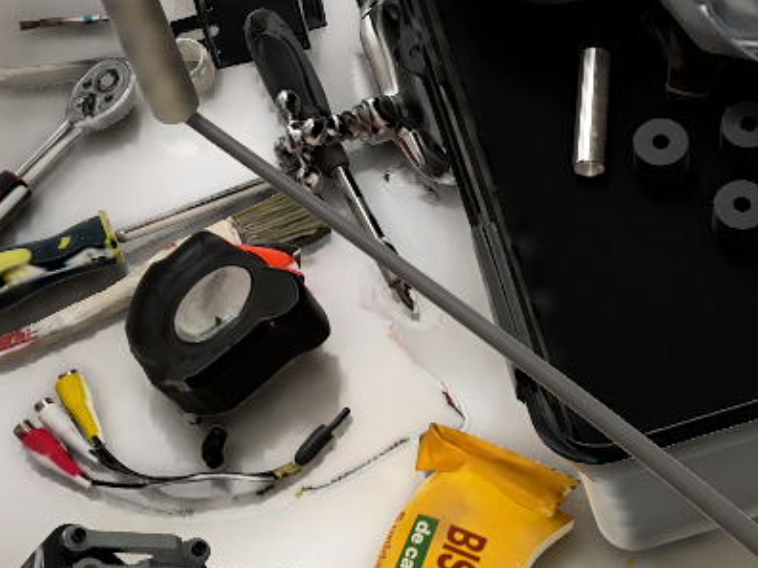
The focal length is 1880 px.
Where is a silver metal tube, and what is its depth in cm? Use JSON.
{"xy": [596, 79], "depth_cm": 94.7}
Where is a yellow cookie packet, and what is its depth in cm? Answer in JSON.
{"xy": [445, 532], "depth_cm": 82.5}
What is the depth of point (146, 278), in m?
0.88
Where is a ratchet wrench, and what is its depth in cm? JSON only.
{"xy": [111, 90], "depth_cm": 95.3}
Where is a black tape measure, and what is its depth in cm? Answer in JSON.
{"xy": [190, 345], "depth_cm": 85.4}
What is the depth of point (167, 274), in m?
0.88
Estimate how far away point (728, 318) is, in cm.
89.7
